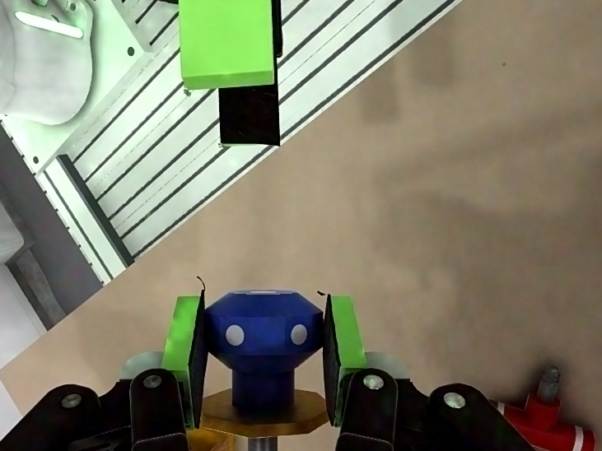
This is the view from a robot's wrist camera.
Question: Please report the distance between the lens and the spot at (179, 2). Answer in m.
Answer: Roughly 0.127 m from the viewpoint.

Question: Please report the distance between the lens and the blue knob near (281, 332). Answer in m.
Answer: Roughly 0.151 m from the viewpoint.

Question: Please report the distance between the lens and the spot at (313, 58). Answer in m.
Answer: Roughly 0.515 m from the viewpoint.

Question: Please report the distance between the lens and the red knob near (541, 425). Answer in m.
Answer: Roughly 0.335 m from the viewpoint.

Question: Please report the distance between the lens and the octagonal wooden disc near (276, 423). Answer in m.
Answer: Roughly 0.148 m from the viewpoint.

Question: Please report the distance between the lens and the spot at (375, 205). Answer in m.
Answer: Roughly 0.365 m from the viewpoint.

Question: Find the distance between the spot at (259, 311) and the camera. Answer in m.
Answer: Its depth is about 0.152 m.

